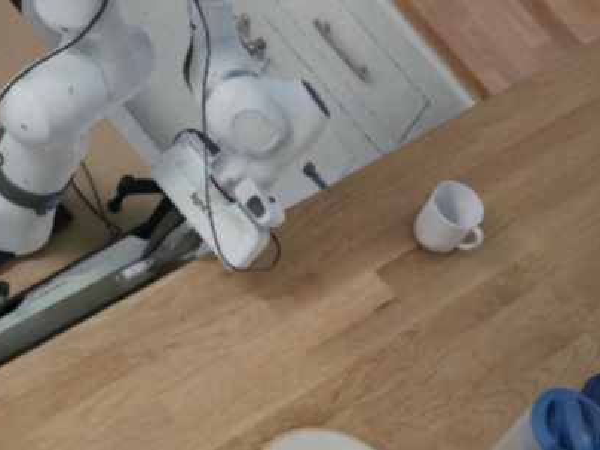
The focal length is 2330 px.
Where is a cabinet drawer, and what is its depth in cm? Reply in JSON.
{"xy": [355, 64], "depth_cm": 390.6}
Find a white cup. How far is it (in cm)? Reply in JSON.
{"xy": [450, 216], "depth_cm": 353.6}
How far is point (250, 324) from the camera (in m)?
3.299
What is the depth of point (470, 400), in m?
3.378
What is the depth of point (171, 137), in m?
4.328
